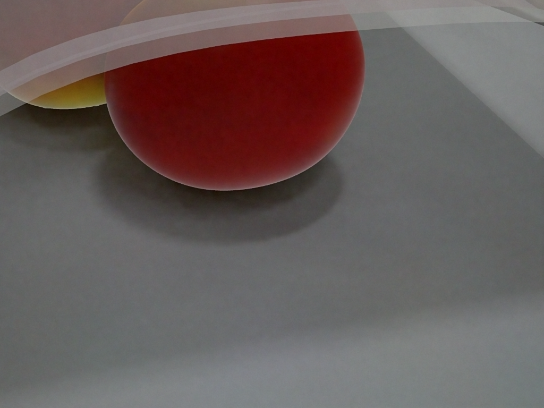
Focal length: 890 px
Query: Check whether the distance from the camera to pixel (238, 173) exceeds 300 mm.
Result: Nope
Query: I'd like to know the distance between pixel (238, 173) and pixel (176, 273).
Result: 32 mm
Query: How distant is pixel (168, 269) from pixel (370, 295)?
Result: 53 mm
Query: Estimate the camera's range to pixel (470, 139).
Result: 302 mm
Query: What is the depth value of pixel (370, 295)?
Result: 229 mm
